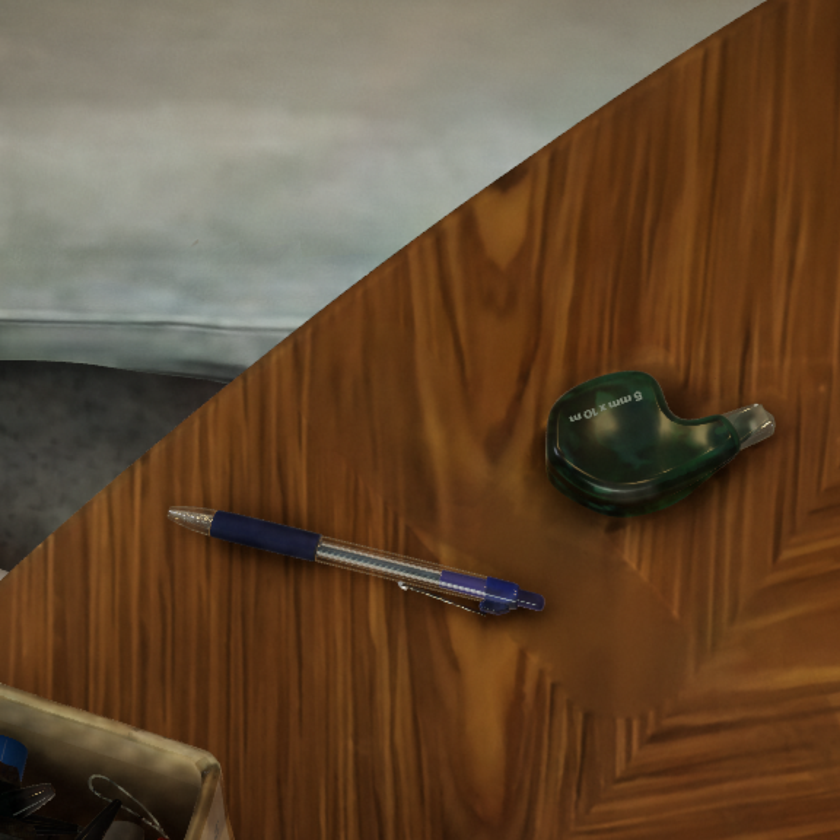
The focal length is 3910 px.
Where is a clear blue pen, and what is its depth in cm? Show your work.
Pixel: (493, 592)
Edges: (167, 515), (541, 609)
Apparent span = √((541 - 167)² + (609 - 515)²) = 386 px
True span ≈ 14.0 cm
Distance from the camera = focal length · true span / apparent span = 3910 · 14.0 / 386 = 141.8 cm
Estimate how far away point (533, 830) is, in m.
1.386
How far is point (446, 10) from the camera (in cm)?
183.8
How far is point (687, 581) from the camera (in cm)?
142.5
